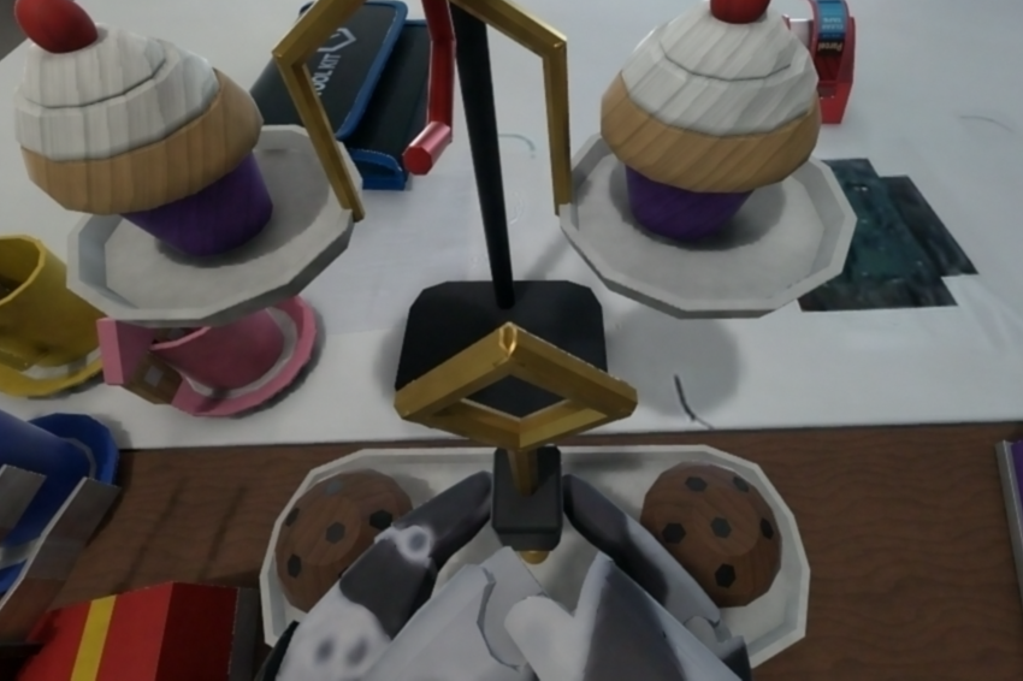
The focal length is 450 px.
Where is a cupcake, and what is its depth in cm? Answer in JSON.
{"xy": [732, 101], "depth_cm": 8.3}
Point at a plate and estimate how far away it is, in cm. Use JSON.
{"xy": [723, 266], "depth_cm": 11.3}
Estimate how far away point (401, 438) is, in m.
0.253
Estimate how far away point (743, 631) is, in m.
0.165
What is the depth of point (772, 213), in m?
0.122
